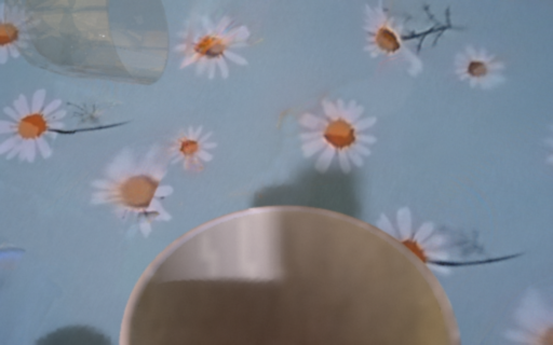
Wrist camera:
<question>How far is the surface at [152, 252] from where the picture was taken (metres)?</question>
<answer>about 0.232 m</answer>
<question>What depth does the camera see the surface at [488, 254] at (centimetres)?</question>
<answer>about 22.4 cm</answer>
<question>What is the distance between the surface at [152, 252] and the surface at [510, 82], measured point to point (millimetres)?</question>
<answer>about 313 mm</answer>
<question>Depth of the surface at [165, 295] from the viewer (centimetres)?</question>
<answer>about 9.1 cm</answer>
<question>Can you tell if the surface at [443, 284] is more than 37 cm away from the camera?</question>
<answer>no</answer>
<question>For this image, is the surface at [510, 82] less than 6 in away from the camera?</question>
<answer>no</answer>
